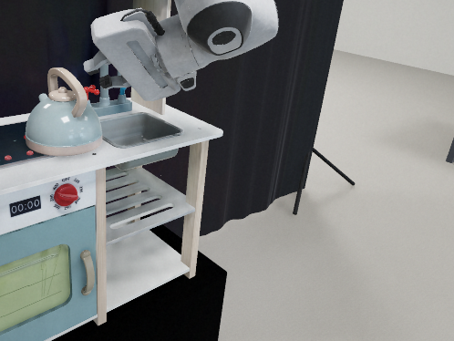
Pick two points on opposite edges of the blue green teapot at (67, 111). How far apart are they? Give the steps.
Actual span ≈ 10.3 cm
Opposite edges: (32, 111), (94, 111)
Span in the image = 94 − 32 = 62 px
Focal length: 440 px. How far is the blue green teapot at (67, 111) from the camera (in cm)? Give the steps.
Distance = focal length × actual span ÷ span in the image = 440 × 10.3 ÷ 62 = 73.1 cm
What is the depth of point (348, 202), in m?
2.342
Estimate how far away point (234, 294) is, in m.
1.623
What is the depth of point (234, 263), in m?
1.796
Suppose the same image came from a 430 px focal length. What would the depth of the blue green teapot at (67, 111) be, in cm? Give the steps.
Distance = focal length × actual span ÷ span in the image = 430 × 10.3 ÷ 62 = 71.4 cm
